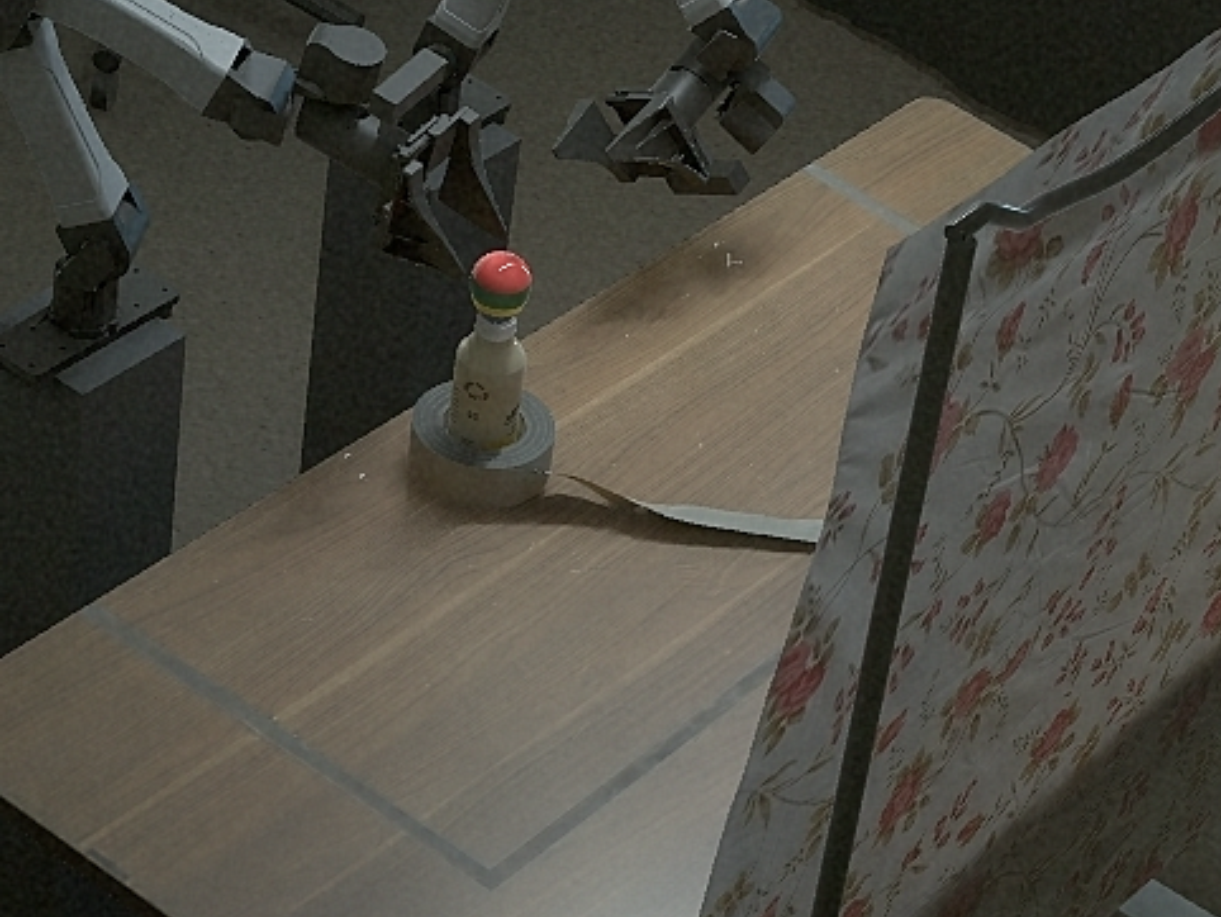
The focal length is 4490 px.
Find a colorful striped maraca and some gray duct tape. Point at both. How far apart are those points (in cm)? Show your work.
Colorful striped maraca: pixel (495, 287), depth ≈ 410.1 cm
Gray duct tape: pixel (497, 472), depth ≈ 418.3 cm
Offset in the image plane ≈ 16.9 cm
Depth offset = 418.3 - 410.1 = 8.2 cm
Total distance = √(offset in the image plane² + depth offset²) = √(16.9² + 8.2²) = 18.8 cm
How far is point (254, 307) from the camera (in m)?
5.816
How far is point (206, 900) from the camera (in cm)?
376.3
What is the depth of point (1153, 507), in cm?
387.0
